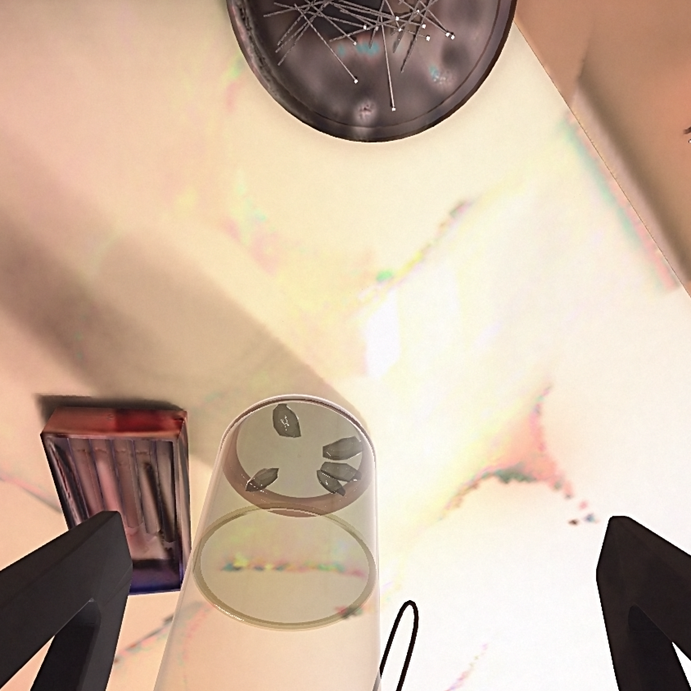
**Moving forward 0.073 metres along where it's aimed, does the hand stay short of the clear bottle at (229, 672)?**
No

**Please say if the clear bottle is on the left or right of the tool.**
Left

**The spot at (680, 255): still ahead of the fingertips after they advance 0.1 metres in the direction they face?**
Yes

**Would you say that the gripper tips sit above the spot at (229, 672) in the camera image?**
Yes

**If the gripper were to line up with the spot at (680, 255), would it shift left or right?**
Right

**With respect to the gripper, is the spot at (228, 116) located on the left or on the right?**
Left

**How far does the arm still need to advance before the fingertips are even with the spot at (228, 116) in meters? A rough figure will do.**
0.17 metres

